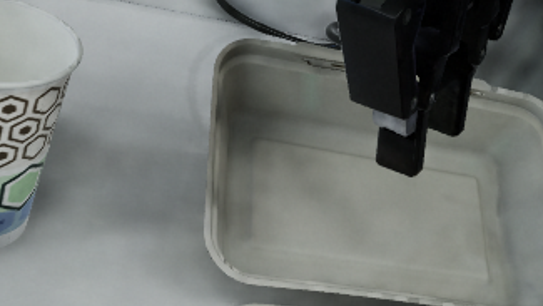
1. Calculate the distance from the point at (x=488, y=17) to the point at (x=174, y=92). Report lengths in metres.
around 0.329 m
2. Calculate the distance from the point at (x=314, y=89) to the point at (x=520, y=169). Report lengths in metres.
around 0.152 m
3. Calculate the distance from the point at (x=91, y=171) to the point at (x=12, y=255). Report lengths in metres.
around 0.096 m
